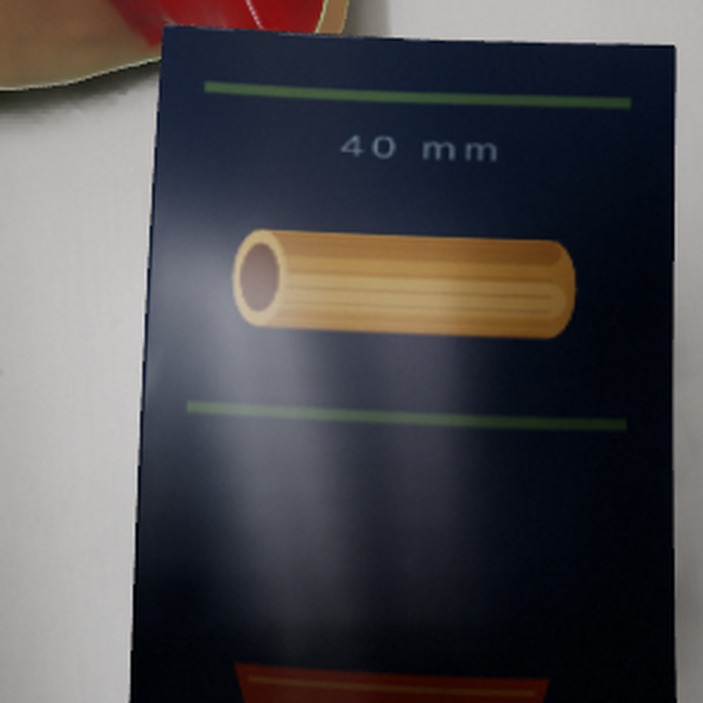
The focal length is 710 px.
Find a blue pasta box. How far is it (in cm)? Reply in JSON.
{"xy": [333, 421], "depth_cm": 9.3}
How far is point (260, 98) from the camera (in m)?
0.099
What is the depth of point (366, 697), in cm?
8.9
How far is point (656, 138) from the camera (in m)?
0.099
